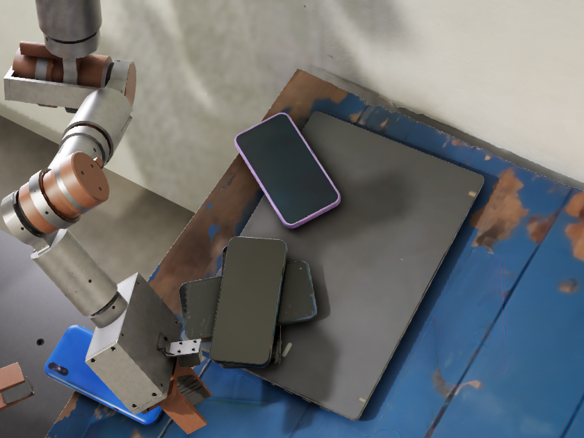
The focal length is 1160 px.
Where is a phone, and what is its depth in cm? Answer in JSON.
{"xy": [288, 190], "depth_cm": 149.3}
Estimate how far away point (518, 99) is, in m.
1.441
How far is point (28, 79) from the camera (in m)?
1.375
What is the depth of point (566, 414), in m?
1.378
